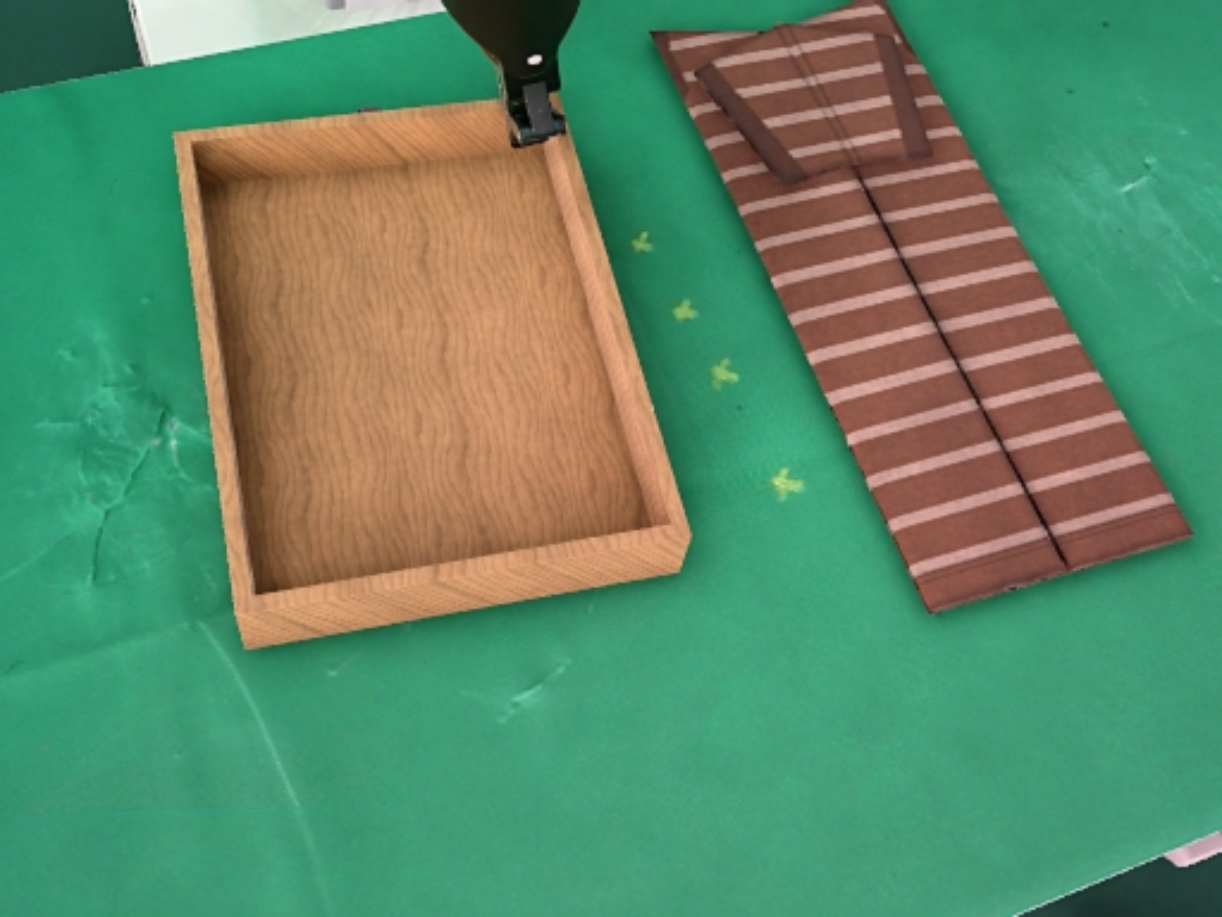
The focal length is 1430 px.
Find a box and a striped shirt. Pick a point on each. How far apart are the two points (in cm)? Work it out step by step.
Box: pixel (349, 349), depth ≈ 73.5 cm
Striped shirt: pixel (841, 144), depth ≈ 83.3 cm
Offset in the image plane ≈ 29.8 cm
Depth offset = 83.3 - 73.5 = 9.8 cm
Total distance = √(offset in the image plane² + depth offset²) = √(29.8² + 9.8²) = 31.4 cm
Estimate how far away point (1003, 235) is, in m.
0.818
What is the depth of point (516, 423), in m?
0.724
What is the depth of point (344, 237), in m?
0.771
